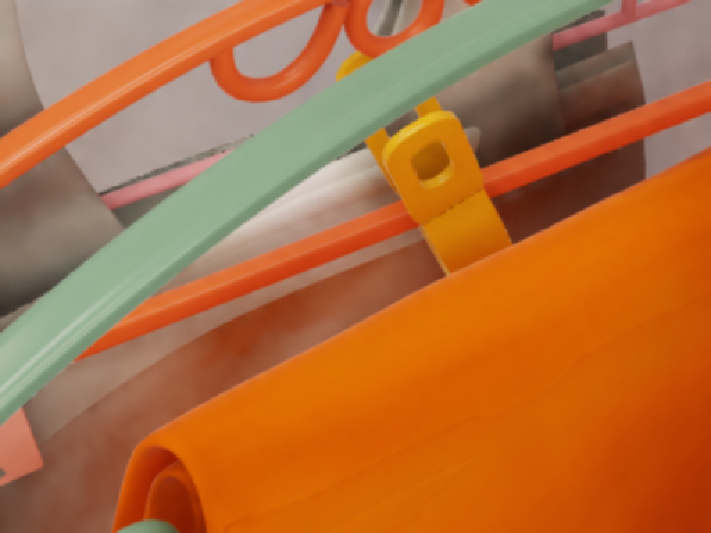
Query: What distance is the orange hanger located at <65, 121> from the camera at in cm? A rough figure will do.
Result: 47 centimetres
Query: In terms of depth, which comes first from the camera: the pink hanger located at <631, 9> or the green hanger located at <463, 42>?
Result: the green hanger
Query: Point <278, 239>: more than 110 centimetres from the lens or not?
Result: no
